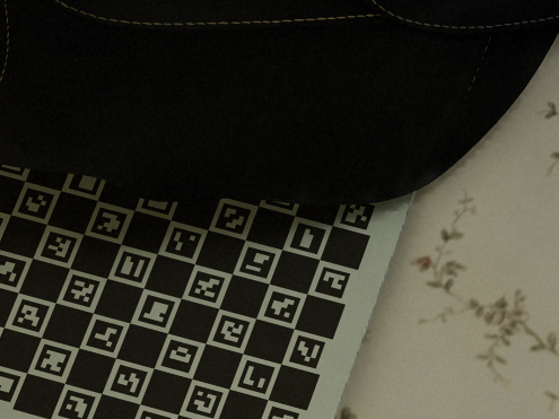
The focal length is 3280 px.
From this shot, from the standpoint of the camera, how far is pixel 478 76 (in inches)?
63.07

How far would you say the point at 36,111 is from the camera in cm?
146.4

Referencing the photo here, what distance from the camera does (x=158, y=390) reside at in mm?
1598

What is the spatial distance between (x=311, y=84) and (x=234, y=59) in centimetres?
4.0

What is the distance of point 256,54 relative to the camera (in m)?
1.538

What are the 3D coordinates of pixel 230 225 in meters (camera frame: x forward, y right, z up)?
(1.643, -0.024, -0.008)

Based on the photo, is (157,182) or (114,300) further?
(114,300)

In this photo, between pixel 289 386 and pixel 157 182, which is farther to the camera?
pixel 289 386

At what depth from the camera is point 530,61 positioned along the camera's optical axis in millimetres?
1620

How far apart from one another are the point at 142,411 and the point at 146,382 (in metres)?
0.016

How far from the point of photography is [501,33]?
160.3 centimetres

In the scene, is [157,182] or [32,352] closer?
[157,182]

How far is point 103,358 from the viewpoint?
160.8 cm

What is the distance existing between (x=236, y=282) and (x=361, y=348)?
7.1 centimetres

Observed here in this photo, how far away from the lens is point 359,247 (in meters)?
1.634

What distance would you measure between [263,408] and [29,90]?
0.715 ft

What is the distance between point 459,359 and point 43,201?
22.4cm

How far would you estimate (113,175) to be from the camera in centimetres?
146.9

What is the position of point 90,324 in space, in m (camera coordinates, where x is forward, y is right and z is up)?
(1.618, -0.093, -0.057)

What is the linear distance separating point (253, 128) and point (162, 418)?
15.9 cm

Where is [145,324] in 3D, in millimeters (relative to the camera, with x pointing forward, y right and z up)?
(1617, -66, -57)
